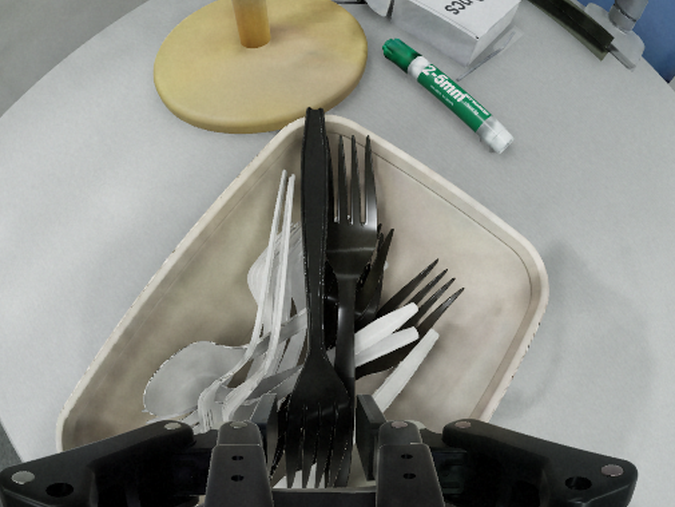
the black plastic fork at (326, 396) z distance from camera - 136 millimetres
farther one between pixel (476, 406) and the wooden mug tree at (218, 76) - The wooden mug tree at (218, 76)
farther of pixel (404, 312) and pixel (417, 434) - Pixel (404, 312)
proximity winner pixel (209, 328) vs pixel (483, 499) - Pixel (483, 499)
